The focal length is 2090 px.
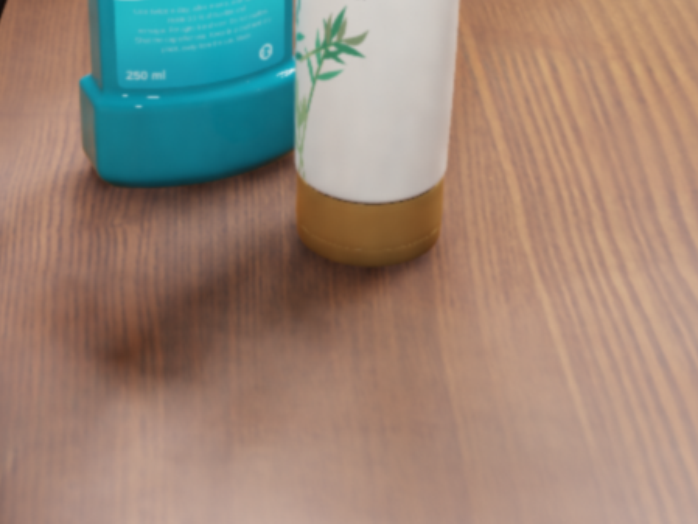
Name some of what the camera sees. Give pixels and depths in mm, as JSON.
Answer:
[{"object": "white lotion tube", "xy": [384, 90], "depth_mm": 625}]

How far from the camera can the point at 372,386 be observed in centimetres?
60.7

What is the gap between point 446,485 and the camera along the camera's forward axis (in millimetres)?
569

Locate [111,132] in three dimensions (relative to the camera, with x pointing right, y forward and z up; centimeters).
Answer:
(-7.7, 68.1, 4.2)

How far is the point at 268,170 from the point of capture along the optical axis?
2.333ft

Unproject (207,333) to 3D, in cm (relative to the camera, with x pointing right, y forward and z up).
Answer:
(-4.2, 62.8, -2.1)

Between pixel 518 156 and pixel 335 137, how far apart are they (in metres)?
0.106

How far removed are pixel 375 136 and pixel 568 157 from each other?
0.369 feet

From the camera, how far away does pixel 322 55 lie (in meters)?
0.628

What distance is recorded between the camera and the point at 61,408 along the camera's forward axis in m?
0.595

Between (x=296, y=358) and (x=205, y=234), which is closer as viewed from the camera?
(x=296, y=358)

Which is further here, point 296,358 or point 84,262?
point 84,262

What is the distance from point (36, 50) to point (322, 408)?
246mm

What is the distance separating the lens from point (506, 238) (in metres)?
0.678

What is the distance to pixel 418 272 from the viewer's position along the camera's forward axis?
0.659 m

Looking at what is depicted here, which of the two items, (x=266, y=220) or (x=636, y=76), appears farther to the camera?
(x=636, y=76)

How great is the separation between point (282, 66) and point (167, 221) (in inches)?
2.58

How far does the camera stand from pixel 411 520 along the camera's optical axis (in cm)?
55.7
